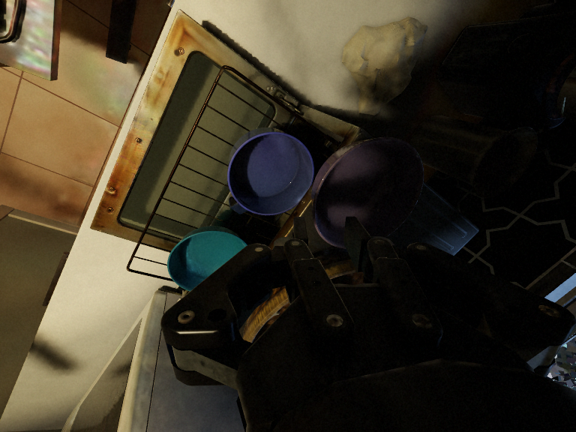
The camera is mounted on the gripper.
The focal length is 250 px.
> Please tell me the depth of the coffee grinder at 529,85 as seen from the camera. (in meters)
The coffee grinder at 529,85 sits about 0.373 metres away.
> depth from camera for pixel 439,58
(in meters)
0.491 metres, roughly.
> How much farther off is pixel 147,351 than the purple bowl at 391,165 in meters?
0.177 metres farther.
